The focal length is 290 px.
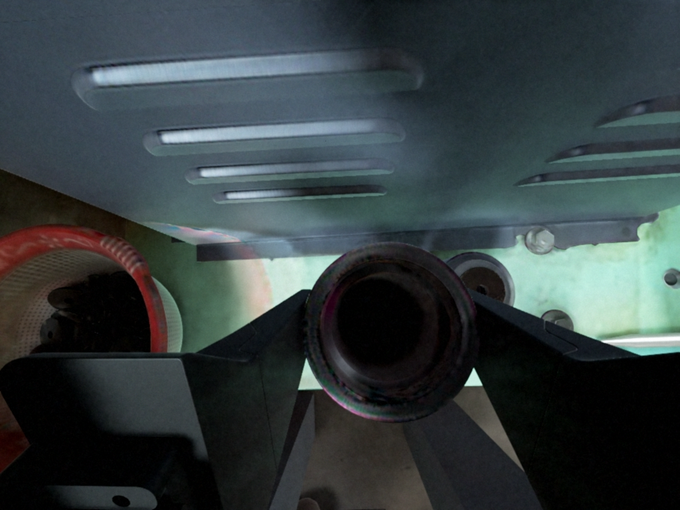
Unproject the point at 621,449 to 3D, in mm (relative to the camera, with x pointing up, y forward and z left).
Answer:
(-33, 48, -47)

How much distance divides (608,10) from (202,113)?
0.402 feet

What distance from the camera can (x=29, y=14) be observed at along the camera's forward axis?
6.6 centimetres

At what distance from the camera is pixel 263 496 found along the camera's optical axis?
0.221ft

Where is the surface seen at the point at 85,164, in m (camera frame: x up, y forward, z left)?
(0.042, 0.133, 0.117)

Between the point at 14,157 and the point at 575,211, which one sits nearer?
the point at 14,157

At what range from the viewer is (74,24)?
2.76 inches

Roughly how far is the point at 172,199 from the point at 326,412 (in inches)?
39.43

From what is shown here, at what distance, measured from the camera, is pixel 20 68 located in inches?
3.20

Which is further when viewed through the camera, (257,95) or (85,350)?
(85,350)

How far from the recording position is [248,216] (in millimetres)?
219

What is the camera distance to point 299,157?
0.137 meters

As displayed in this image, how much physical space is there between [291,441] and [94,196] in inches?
26.80

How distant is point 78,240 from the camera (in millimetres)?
223

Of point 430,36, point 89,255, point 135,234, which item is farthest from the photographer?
point 135,234

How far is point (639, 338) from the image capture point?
0.855 feet

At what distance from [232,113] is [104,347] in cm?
27.4
